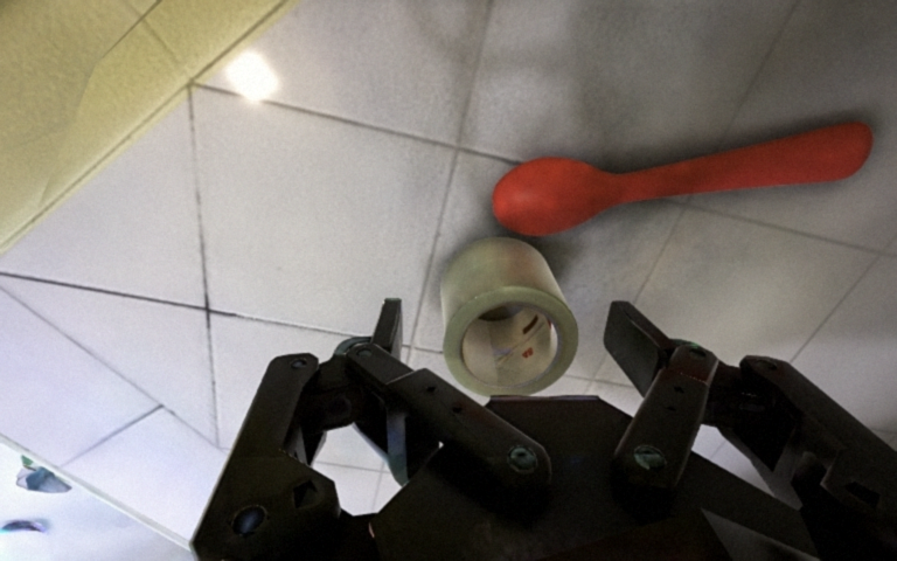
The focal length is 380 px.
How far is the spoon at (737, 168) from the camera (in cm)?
15.6
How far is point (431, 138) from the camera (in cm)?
16.1
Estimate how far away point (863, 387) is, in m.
0.230
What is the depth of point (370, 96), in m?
0.153
